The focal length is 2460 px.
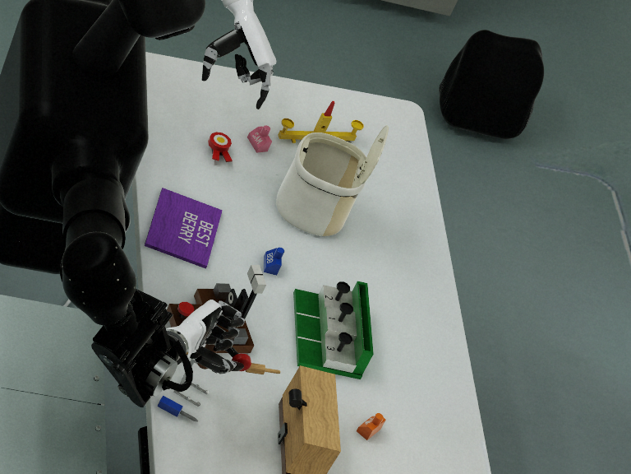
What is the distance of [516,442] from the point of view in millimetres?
5169

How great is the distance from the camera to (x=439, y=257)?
14.477 ft

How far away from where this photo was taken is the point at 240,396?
399.7cm

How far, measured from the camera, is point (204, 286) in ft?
13.607

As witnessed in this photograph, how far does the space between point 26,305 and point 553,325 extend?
1.460 meters

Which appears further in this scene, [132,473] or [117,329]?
[132,473]

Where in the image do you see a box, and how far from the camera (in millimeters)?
(300, 428), 3872 millimeters

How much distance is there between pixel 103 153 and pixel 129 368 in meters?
0.344

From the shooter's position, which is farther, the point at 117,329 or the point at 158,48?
the point at 158,48

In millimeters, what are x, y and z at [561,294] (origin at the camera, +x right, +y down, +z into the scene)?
(557, 129, 5558)

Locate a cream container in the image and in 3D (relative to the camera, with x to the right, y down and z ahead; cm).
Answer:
[335, 171], at (3.6, -11.7, 439.4)

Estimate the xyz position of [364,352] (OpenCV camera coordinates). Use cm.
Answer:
(8.1, 19.2, 407.9)

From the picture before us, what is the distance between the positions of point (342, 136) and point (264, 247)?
36.0cm

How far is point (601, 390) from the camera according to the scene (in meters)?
5.377

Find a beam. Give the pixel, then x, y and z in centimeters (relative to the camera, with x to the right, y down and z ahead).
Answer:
(343,135), at (5.2, -18.7, 453.5)

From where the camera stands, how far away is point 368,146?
14.975 feet

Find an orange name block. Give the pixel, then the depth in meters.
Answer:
(370, 430), 4.011 meters

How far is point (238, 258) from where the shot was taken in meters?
4.226

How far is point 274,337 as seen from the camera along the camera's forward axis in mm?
4120

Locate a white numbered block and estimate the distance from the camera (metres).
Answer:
[333, 313], 4.149 metres

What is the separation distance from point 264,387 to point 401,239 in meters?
0.509

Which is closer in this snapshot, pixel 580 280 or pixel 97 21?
pixel 97 21

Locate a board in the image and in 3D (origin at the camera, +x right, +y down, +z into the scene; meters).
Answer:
(190, 217), at (-0.216, -0.033, 4.245)
